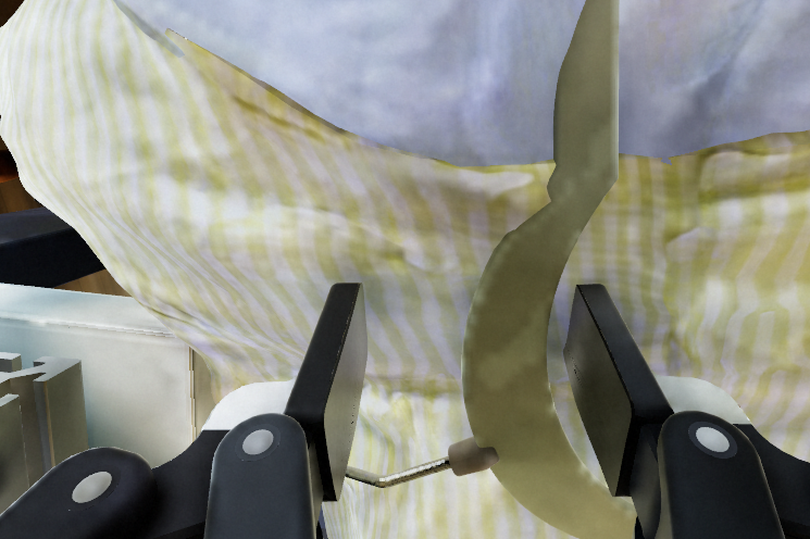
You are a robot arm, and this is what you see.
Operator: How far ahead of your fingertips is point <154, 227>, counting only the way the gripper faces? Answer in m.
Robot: 0.008 m.
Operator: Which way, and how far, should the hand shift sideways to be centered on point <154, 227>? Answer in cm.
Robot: About 7.3 cm to the left.
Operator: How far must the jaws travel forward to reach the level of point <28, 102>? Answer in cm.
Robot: 2.9 cm along the approach axis.
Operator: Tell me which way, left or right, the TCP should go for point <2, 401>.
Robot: Point <2, 401>? left.
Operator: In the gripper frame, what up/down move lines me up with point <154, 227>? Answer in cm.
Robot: Go 1.8 cm up.
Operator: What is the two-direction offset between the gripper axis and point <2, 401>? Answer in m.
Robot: Go 0.135 m to the left and 0.041 m down.
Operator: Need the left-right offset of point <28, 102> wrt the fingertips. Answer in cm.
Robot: Estimate: 11.0 cm to the left.
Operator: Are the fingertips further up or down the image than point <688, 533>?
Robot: In the image, the fingertips appear further up.
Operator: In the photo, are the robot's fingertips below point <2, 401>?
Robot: No.
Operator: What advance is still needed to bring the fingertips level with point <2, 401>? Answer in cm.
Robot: 1.0 cm along the approach axis.
